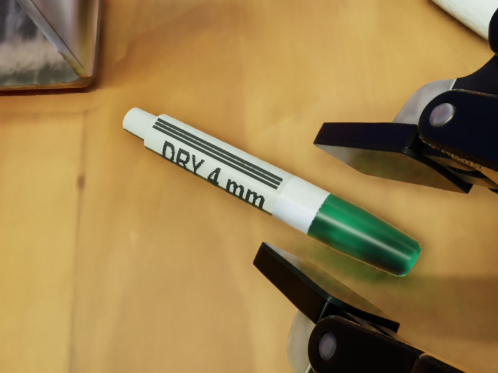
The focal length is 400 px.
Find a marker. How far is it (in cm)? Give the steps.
Pixel: (201, 154)
Opposite edges: (212, 185), (232, 145)
Apparent size = √((232 − 212)² + (185 − 145)²) = 45 px
Physical size ≈ 1.7 cm
Distance = focal length × physical size ÷ apparent size = 400 × 1.7 ÷ 45 = 15.1 cm
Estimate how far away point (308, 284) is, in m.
0.091
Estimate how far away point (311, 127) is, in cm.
16.5
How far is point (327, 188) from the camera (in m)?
0.157
